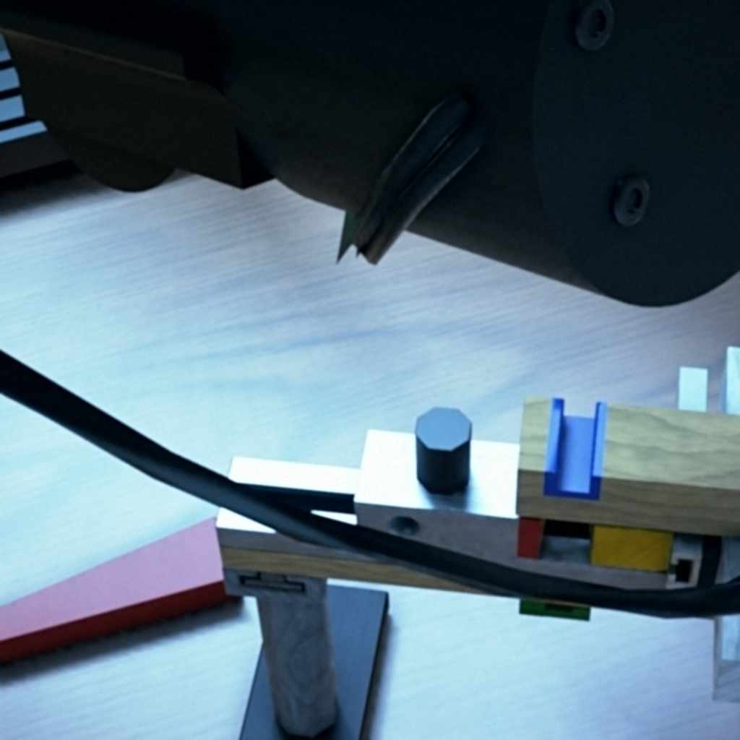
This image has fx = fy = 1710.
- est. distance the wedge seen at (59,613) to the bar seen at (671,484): 26 centimetres.
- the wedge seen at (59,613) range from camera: 59 centimetres.
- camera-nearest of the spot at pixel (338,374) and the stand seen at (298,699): The stand seen at (298,699).
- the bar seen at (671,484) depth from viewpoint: 42 centimetres.
